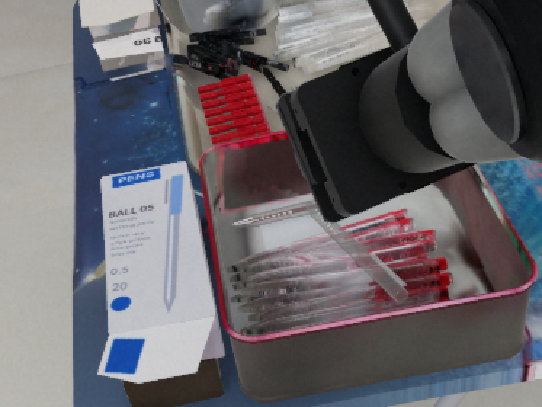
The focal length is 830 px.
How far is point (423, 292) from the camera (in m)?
0.519
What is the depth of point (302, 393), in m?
0.489
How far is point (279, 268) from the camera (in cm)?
54.2
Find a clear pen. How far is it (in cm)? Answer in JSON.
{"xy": [281, 272], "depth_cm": 53.8}
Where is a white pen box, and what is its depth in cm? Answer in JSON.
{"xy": [151, 310], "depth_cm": 46.1}
